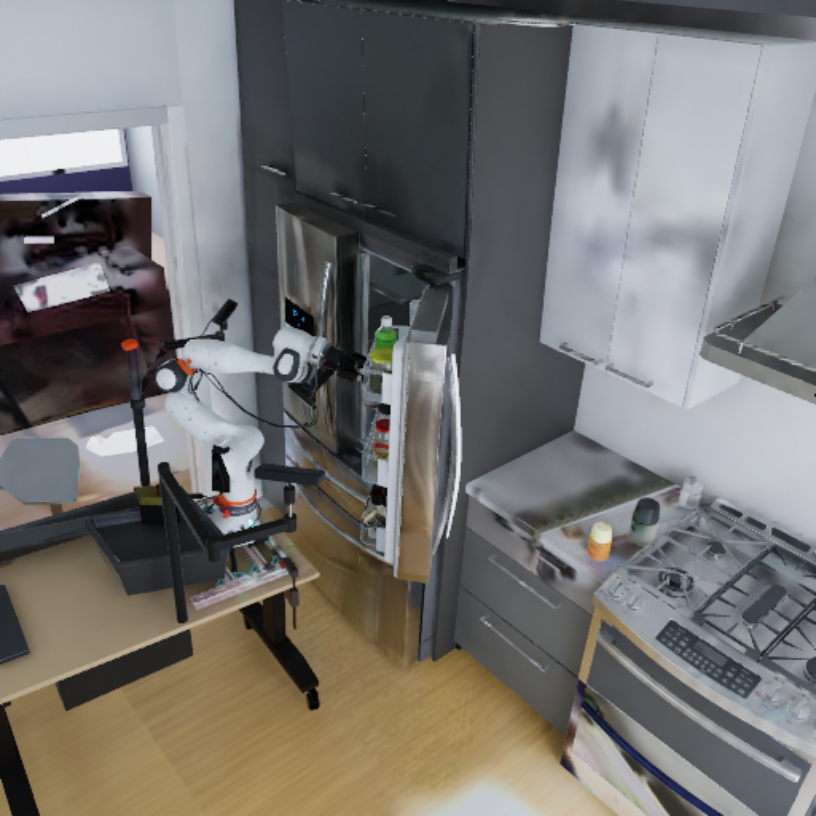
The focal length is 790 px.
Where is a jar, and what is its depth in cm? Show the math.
Pixel: (647, 513)
Edges: (638, 544), (650, 499)
Span in the image = sqrt((650 - 638)**2 + (544 - 499)**2) = 47 px
Actual span ~ 16.4 cm
Depth = focal length * actual span / span in the image = 790 * 16.4 / 47 = 275.7 cm
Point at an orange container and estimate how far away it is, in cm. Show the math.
Pixel: (598, 545)
Edges: (596, 560), (603, 522)
Span in the image = sqrt((603 - 596)**2 + (560 - 522)**2) = 39 px
Actual span ~ 13.4 cm
Depth = focal length * actual span / span in the image = 790 * 13.4 / 39 = 271.4 cm
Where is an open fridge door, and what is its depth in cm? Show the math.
Pixel: (400, 536)
Edges: (408, 579), (414, 299)
Span in the image = sqrt((414 - 408)**2 + (579 - 299)**2) = 280 px
Actual span ~ 89.6 cm
Depth = focal length * actual span / span in the image = 790 * 89.6 / 280 = 252.8 cm
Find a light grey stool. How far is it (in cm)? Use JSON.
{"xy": [56, 477], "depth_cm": 334.1}
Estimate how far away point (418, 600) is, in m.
3.184
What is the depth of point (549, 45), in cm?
232.0
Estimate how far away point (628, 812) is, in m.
2.750
